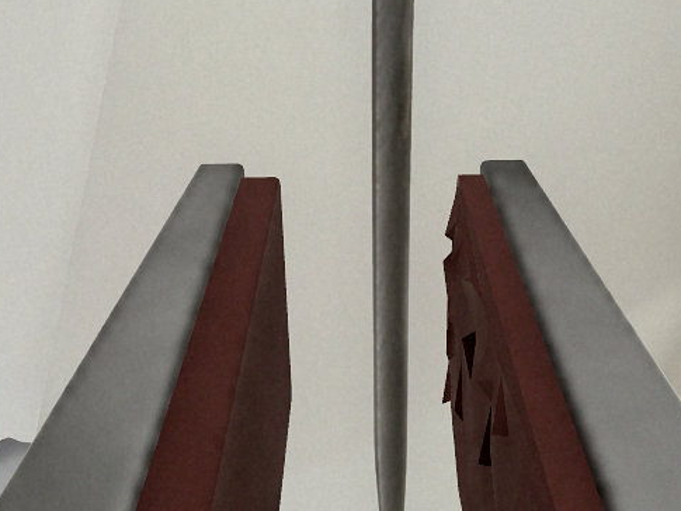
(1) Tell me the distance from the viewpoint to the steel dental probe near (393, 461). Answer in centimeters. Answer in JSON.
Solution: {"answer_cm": 11.1}
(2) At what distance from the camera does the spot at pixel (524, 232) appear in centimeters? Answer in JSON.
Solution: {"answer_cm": 5.9}
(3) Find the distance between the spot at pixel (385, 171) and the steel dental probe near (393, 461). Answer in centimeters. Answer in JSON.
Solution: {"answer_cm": 3.8}
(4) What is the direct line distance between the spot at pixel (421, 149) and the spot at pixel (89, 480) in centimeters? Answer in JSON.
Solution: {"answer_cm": 6.7}
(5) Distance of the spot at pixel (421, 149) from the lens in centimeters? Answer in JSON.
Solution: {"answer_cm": 9.8}
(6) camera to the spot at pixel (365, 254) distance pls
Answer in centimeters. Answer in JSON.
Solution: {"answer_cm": 10.6}
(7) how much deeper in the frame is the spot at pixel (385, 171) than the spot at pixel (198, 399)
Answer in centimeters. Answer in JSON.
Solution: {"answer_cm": 5.1}
